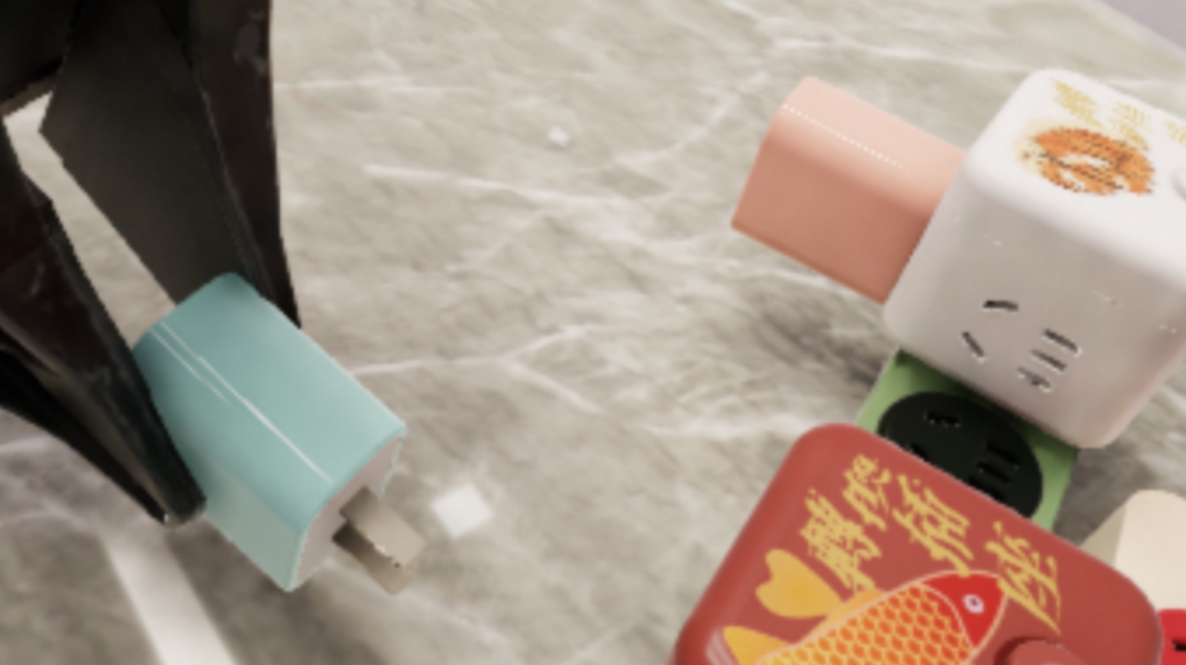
Input: How far does the light blue plug at (281, 453) extend at its longest, in cm?
Output: 6.1 centimetres
Input: Distance of the white cube plug at (1096, 176) from the lens, in cm?
Output: 23.0 centimetres
Input: how far apart the salmon pink plug at (795, 201) and the light blue plug at (281, 453)
Measure in cm.
Output: 14.8 centimetres
Input: How much is the width of the salmon pink plug at (795, 201), in cm?
Output: 4.3 centimetres
